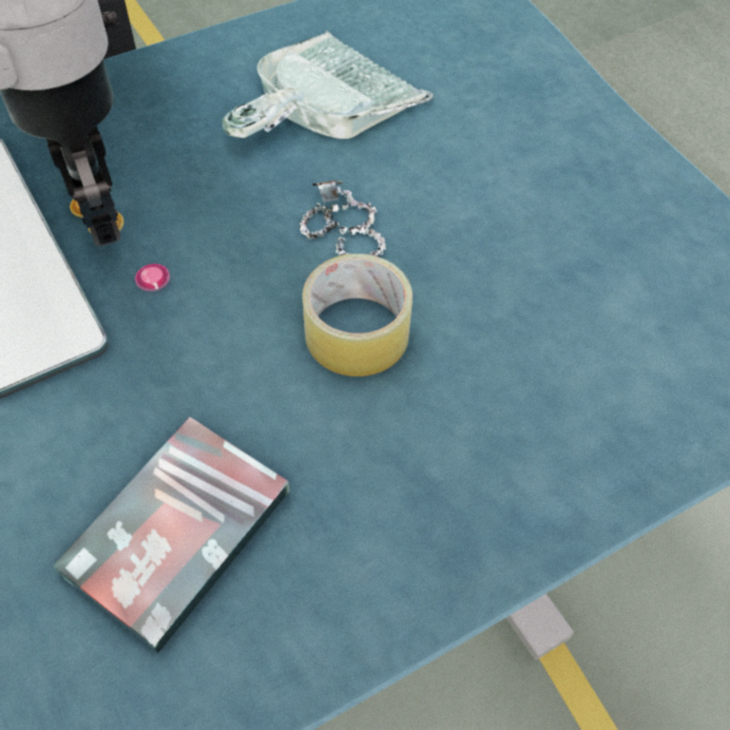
the spot at pixel <336, 361> depth	71 centimeters
the spot at pixel <222, 347> z-depth	73 centimeters
camera range to the pink whiteboard magnet at pixel <148, 279>	76 centimeters
